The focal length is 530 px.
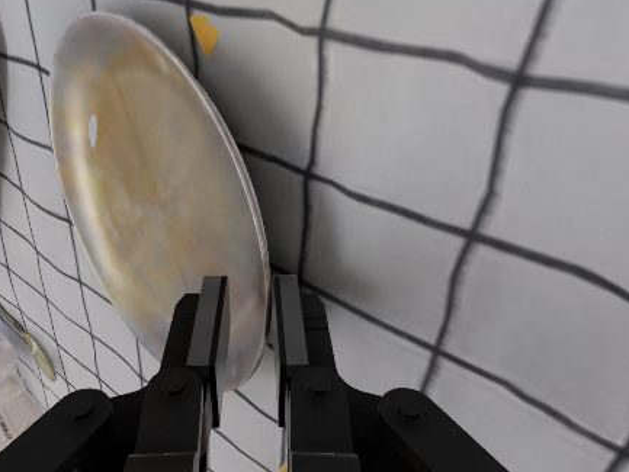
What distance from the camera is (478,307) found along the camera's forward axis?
0.456 feet

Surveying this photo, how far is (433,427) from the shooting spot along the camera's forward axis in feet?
0.352

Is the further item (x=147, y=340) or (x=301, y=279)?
(x=147, y=340)

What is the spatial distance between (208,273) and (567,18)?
129mm

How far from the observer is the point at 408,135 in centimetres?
13.0

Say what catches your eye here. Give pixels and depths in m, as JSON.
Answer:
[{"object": "round dish", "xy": [159, 236], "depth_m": 0.202}, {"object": "translucent spoon", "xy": [31, 343], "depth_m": 0.371}]

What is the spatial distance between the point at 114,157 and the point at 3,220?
0.532 ft

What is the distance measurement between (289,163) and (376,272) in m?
0.040

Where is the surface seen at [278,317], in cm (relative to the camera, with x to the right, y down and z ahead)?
(-0.9, 2.1, 13.3)

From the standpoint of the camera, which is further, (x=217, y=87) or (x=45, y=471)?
(x=217, y=87)

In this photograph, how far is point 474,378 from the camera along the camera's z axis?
0.149m

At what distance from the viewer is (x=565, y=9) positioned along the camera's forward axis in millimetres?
102

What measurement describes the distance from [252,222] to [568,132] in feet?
0.277

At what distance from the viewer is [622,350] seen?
122 millimetres

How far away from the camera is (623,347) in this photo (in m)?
0.121

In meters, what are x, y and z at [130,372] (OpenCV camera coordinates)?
(-0.104, 0.077, 0.287)

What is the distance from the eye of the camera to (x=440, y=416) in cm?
11.0

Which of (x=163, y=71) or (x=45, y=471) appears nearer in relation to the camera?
(x=45, y=471)
